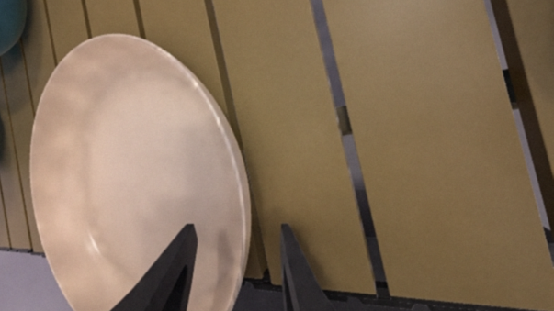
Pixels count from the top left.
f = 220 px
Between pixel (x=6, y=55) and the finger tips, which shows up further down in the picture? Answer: In the picture, the finger tips appear further down.
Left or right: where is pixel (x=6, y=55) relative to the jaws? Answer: For pixel (x=6, y=55), it's left.
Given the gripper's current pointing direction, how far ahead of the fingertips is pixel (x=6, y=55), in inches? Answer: Roughly 7.3 inches.
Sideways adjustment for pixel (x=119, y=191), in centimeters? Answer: Roughly 9.3 centimeters to the left.
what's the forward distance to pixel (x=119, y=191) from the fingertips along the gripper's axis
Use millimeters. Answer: I'd say 54 millimeters.
